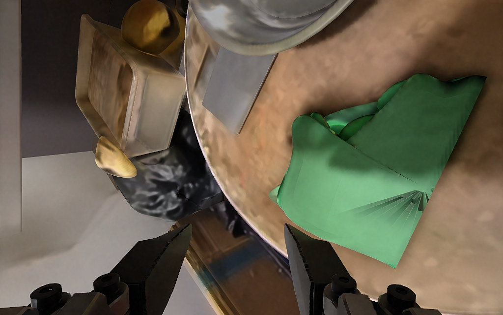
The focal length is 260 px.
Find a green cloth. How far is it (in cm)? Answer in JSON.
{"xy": [327, 190], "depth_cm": 21.3}
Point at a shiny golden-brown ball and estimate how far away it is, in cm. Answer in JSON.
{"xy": [141, 33], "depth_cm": 39.1}
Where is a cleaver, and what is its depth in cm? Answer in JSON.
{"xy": [234, 91], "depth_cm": 28.0}
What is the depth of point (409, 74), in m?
0.180
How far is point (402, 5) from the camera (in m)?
0.177
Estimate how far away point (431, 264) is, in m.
0.186
